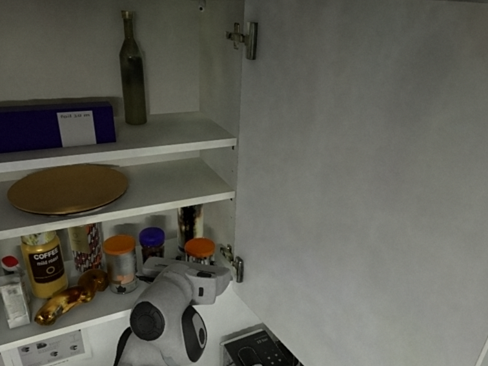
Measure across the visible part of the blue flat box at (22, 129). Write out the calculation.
Physical size ≈ 8.5 cm
Endpoints: (21, 105), (24, 151)
Apparent size = √((24 - 21)² + (151 - 105)²) = 46 px
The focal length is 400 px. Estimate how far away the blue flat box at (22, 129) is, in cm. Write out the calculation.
Distance = focal length × physical size / apparent size = 400 × 8.5 / 46 = 73.9 cm
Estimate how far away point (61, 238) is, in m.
1.079
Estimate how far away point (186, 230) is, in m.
1.130
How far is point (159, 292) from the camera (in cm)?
74.7
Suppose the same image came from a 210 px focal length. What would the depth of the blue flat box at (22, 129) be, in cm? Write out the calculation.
Distance = focal length × physical size / apparent size = 210 × 8.5 / 46 = 38.8 cm
